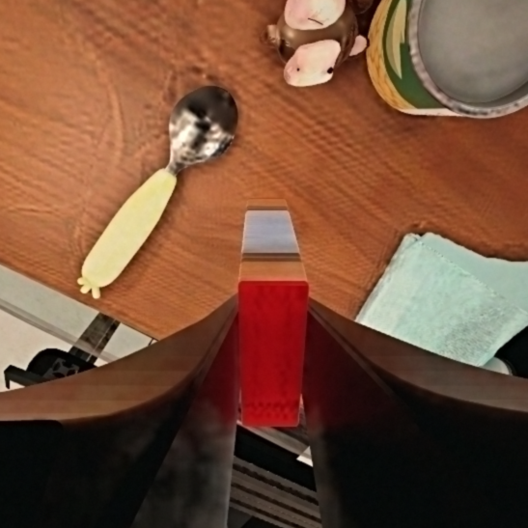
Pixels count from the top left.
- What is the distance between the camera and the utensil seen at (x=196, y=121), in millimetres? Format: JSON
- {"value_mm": 167}
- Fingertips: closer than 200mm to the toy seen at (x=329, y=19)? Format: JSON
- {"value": true}
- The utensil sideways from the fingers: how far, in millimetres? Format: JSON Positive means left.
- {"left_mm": 34}
